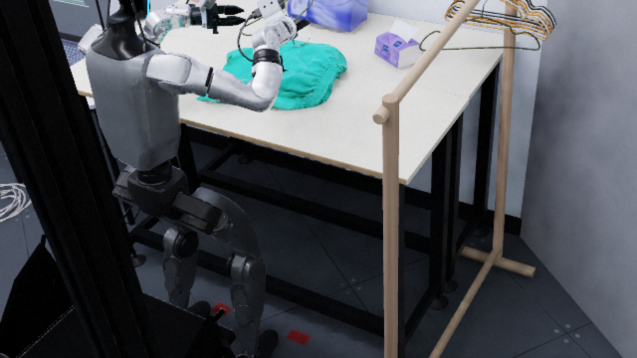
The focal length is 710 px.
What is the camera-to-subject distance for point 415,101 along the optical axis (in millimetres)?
1886

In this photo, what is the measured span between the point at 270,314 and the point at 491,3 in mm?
1221

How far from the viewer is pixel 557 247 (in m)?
2.323

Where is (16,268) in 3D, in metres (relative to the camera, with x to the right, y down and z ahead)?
(-1.130, 0.337, 2.638)

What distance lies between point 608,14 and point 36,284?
1589mm

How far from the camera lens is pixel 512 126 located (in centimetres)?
233.7

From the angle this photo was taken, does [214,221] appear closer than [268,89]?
No

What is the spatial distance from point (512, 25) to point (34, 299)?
1.404m

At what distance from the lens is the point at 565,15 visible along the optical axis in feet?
6.459

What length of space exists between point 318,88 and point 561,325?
42.84 inches

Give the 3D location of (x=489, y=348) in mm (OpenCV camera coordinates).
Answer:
(527, 524, 2178)

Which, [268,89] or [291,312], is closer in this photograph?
[268,89]

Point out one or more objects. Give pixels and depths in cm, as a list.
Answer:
- wooden clothes rack [390,146]: 130.4 cm
- small purple tissue pack [396,40]: 204.2 cm

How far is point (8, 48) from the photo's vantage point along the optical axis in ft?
2.299

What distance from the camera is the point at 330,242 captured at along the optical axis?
2624mm

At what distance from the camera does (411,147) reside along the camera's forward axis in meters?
1.717

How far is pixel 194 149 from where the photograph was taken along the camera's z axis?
10.470ft

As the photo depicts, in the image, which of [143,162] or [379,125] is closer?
[143,162]
